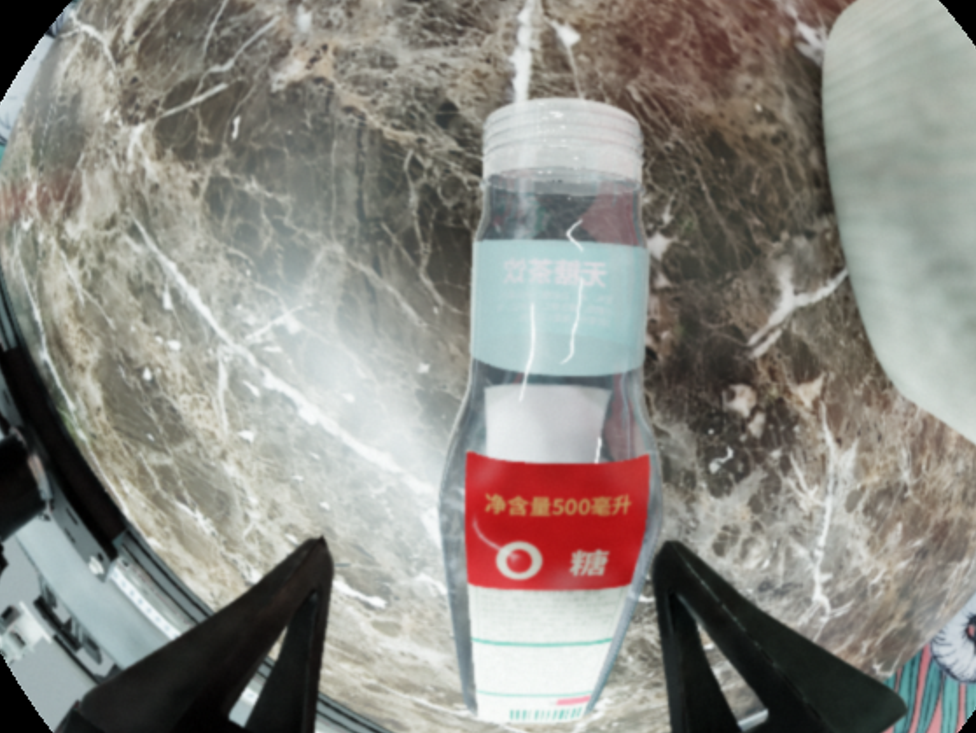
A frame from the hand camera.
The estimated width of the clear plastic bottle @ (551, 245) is 48 mm.
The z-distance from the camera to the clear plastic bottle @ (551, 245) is 71 mm.
